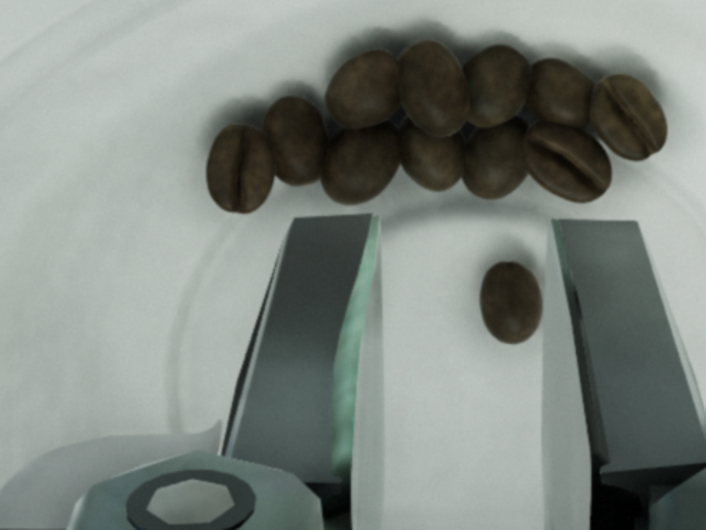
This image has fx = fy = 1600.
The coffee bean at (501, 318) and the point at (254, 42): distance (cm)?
4.4
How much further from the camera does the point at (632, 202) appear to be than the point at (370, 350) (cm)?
8.9
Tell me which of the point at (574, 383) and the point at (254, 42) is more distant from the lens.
point at (254, 42)
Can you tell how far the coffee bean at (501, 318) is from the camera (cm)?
18.9
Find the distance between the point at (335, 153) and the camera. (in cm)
18.2
